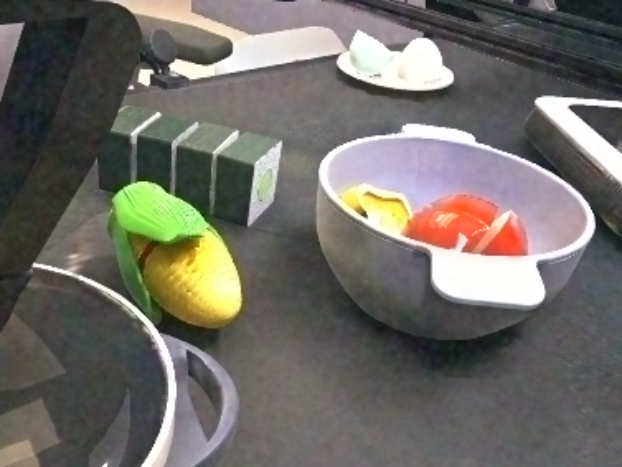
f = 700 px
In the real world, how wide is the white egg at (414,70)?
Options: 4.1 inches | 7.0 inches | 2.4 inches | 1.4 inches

1.4 inches

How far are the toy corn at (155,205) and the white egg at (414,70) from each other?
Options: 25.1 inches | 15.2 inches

15.2 inches

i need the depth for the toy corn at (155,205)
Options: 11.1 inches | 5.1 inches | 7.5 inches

11.1 inches

